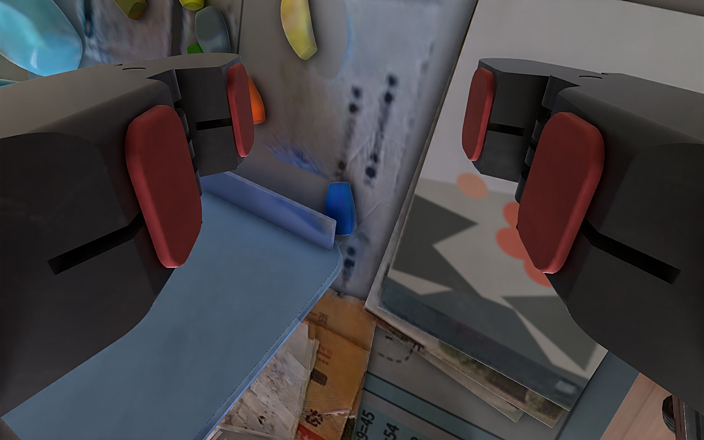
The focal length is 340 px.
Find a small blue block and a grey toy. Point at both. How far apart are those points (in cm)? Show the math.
Small blue block: pixel (344, 205), depth ≈ 28.7 cm
Grey toy: pixel (208, 32), depth ≈ 30.3 cm
Offset across the image ≈ 19.5 cm
Depth offset = 30.3 − 28.7 = 1.6 cm
Straight-line distance = √(offset across the image² + depth offset²) = √(19.5² + 1.6²) = 19.6 cm
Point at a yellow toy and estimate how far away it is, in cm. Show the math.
Position in the image: (297, 10)
Edge pixels: (284, 31), (312, 26)
Size in pixels = √((312 − 284)² + (31 − 26)²) = 28 px
True size ≈ 2.3 cm
Depth = focal length × true size / size in pixels = 340 × 2.3 / 28 = 27.9 cm
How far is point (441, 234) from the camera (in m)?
0.254
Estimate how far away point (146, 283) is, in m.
0.069
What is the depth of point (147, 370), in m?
0.200
